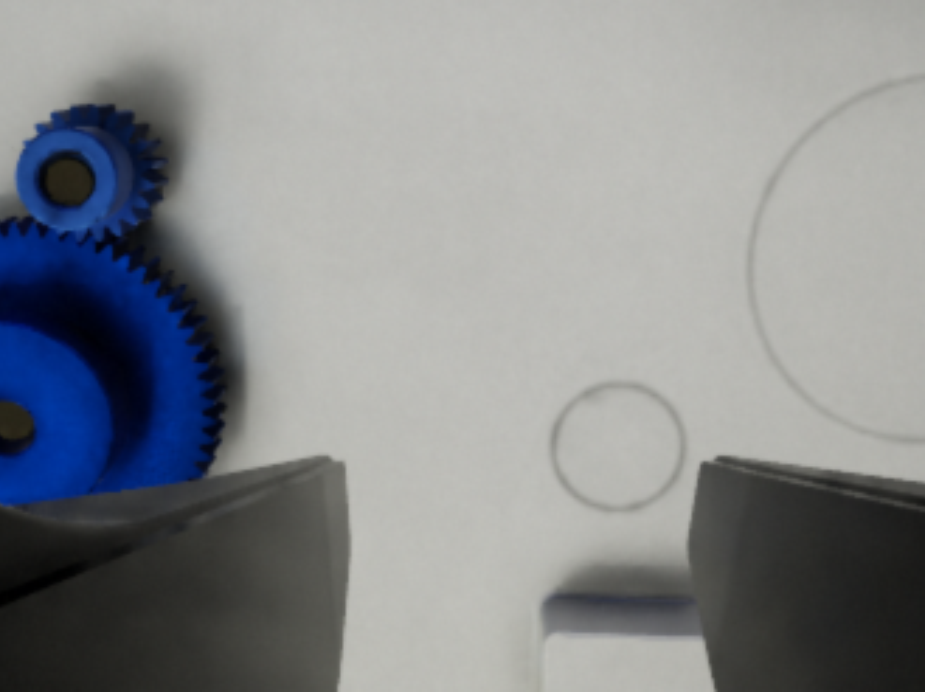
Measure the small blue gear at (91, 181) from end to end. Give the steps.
Physical size: about 2.1 cm
Endpoints: (91, 104), (91, 235)
Apparent size = 235 - 104 = 131 px
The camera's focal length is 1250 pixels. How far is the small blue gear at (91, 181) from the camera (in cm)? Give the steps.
Distance from the camera = focal length * physical size / apparent size = 1250 * 2.1 / 131 = 20.0 cm
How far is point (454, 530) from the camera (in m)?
0.222
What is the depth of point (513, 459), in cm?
21.9
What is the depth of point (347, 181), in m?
0.211
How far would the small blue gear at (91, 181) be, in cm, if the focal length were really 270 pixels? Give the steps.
Distance from the camera = focal length * physical size / apparent size = 270 * 2.1 / 131 = 4.3 cm
